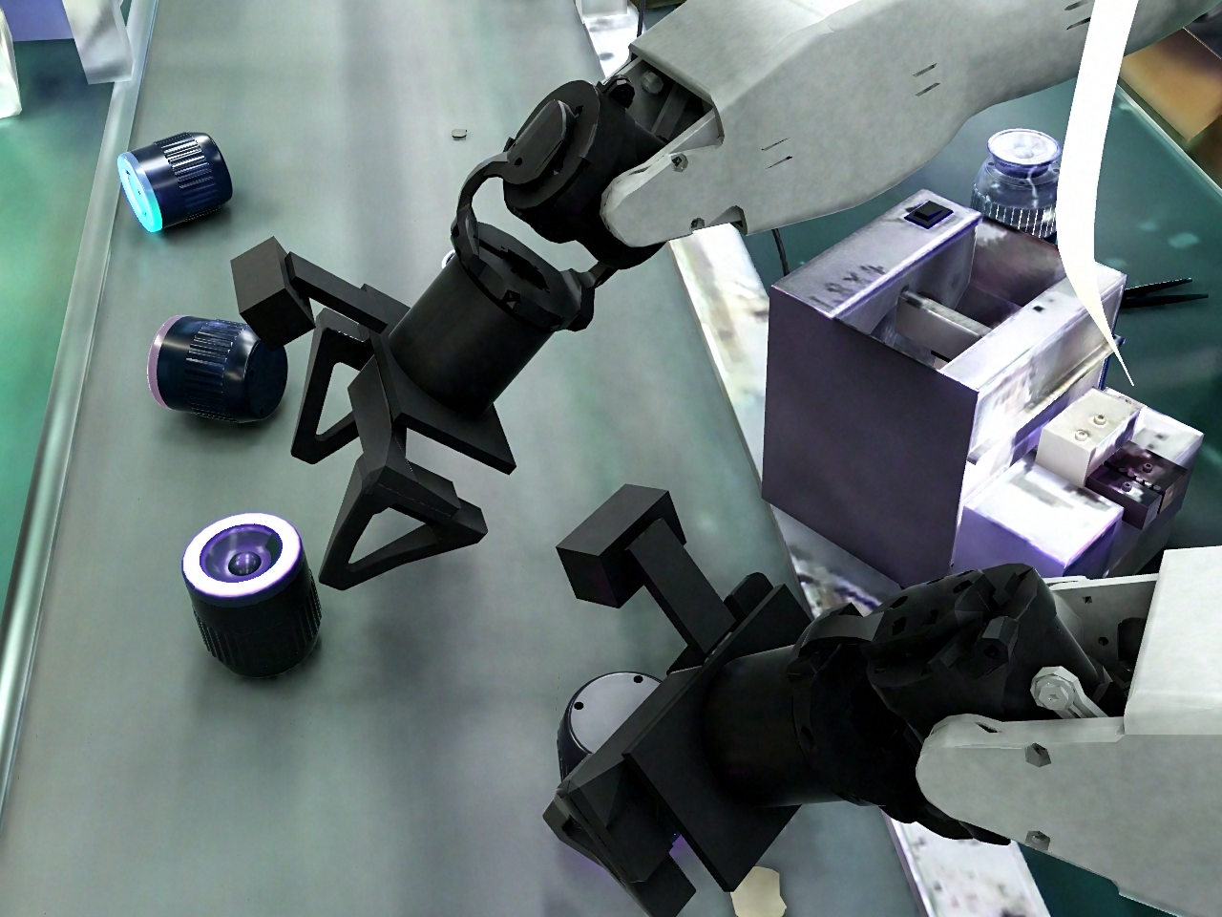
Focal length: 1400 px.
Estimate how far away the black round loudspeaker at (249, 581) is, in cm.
68.7
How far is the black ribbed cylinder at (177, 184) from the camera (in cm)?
97.2
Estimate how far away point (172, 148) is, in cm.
98.5
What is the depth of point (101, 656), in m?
0.711
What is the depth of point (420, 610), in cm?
72.5
